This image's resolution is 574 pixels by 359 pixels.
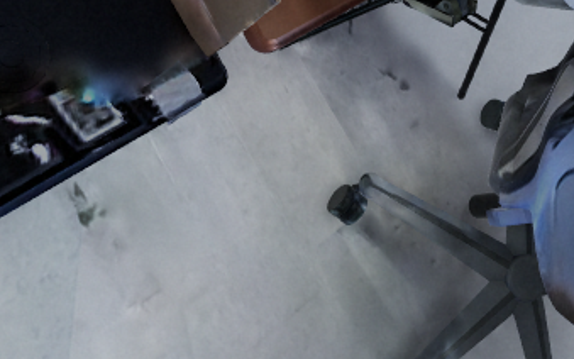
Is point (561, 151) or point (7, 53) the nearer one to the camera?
point (7, 53)

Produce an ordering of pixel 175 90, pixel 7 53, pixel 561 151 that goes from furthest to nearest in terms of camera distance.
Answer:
pixel 561 151 → pixel 175 90 → pixel 7 53

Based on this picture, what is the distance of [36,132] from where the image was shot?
682mm

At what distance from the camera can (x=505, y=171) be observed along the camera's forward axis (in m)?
1.229

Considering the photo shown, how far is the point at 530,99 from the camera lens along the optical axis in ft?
4.110

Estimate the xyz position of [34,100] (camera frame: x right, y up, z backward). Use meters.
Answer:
(-0.220, 0.069, -0.686)

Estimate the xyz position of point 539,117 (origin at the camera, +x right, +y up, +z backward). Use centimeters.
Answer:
(37.6, 9.3, -121.9)

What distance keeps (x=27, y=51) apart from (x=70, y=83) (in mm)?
45

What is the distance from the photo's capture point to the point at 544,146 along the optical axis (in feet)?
3.825

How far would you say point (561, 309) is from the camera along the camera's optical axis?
1.110m

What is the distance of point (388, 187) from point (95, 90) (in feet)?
2.943

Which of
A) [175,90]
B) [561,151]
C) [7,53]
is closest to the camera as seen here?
[7,53]

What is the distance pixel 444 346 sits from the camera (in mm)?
1508

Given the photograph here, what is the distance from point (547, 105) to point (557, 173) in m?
0.126

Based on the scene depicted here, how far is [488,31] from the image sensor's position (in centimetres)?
151.9

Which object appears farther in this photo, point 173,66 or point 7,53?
point 173,66

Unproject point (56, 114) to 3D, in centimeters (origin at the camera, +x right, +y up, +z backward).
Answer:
(-20.2, 5.7, -69.1)

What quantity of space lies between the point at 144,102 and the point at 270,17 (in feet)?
0.454

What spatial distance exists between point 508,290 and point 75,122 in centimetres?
106.3

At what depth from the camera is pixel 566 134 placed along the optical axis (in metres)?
1.129

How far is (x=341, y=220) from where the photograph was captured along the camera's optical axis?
1.562 m

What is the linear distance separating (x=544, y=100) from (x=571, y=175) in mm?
161
